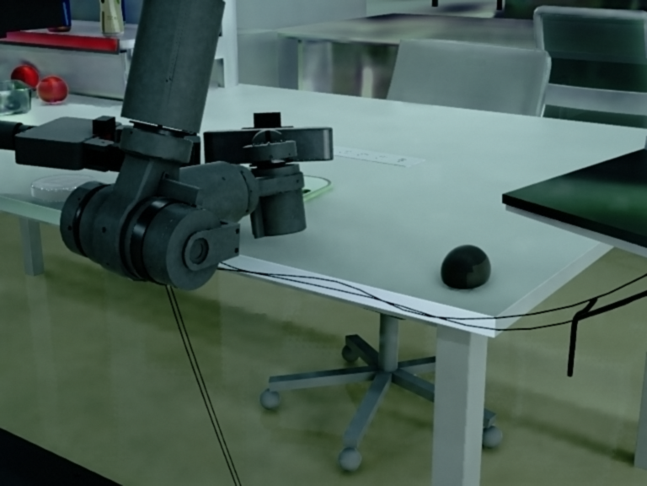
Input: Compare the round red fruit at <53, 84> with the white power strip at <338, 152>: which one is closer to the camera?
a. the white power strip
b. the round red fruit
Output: a.
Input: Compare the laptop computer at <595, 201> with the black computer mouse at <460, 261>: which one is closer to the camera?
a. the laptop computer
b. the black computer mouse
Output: a.
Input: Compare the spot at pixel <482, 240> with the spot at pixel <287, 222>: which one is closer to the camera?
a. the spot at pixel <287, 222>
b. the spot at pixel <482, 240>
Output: a.
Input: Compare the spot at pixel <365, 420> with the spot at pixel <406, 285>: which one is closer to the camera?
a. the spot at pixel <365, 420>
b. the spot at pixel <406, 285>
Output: b.
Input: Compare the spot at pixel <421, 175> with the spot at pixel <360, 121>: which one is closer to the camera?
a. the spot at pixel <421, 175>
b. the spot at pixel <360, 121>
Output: a.
